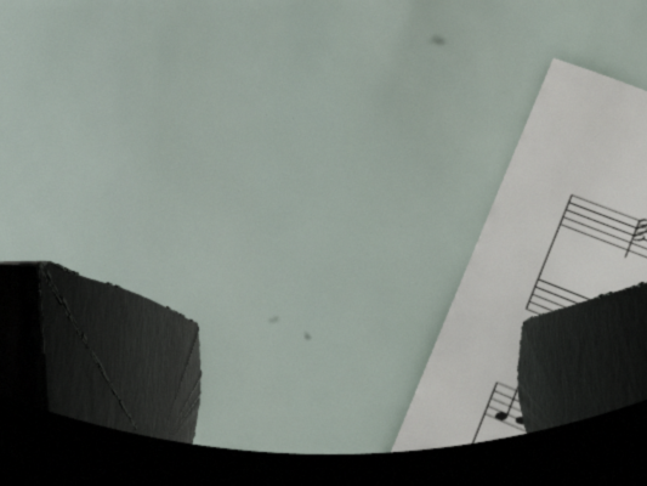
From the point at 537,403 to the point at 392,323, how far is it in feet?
0.25

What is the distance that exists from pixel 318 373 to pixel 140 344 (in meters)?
0.11

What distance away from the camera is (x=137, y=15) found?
0.21 metres

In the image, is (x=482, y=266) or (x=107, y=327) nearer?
(x=107, y=327)

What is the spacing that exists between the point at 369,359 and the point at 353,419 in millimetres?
13

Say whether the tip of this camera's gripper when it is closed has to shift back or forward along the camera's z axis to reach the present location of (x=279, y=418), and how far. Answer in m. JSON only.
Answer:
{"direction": "forward", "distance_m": 0.072}

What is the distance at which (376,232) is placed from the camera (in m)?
0.19

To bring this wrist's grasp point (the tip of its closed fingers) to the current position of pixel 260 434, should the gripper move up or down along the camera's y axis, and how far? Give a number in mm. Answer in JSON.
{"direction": "down", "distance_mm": 33}

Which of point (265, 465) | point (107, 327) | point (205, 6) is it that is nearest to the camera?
point (265, 465)

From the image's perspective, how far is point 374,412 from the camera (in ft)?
0.60

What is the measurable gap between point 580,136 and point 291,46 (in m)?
0.07

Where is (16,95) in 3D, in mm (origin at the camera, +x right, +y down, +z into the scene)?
(-75, -36, 209)

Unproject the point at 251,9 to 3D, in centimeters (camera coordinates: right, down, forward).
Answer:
(-1.7, -5.6, 20.5)

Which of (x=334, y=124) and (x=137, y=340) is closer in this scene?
(x=137, y=340)

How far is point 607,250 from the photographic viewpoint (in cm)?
18.2

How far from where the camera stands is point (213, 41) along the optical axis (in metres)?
0.20

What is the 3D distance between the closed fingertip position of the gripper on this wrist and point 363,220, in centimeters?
7.9

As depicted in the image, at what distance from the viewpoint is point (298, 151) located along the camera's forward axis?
19.6cm

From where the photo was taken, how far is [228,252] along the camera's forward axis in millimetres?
194

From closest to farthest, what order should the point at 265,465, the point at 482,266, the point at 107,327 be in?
the point at 265,465 < the point at 107,327 < the point at 482,266

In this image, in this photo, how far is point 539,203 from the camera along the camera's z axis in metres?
0.18

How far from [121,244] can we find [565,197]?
0.331ft

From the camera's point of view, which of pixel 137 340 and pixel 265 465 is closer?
pixel 265 465

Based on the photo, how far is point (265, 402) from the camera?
187mm

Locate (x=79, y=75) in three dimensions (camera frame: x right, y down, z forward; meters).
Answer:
(-0.059, -0.041, 0.207)

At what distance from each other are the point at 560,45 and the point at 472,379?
0.257 feet

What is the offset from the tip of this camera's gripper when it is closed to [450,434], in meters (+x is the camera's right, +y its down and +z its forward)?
(0.022, 0.031, 0.065)
